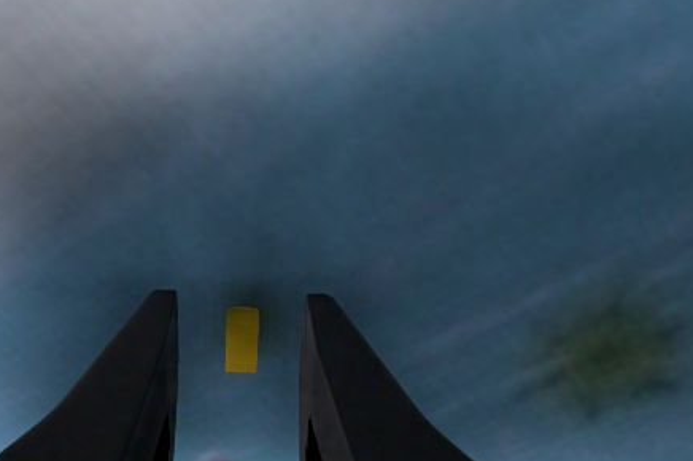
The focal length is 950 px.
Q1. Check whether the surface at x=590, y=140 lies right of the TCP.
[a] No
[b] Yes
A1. [b] Yes

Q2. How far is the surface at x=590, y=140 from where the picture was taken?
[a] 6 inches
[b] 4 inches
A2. [b] 4 inches

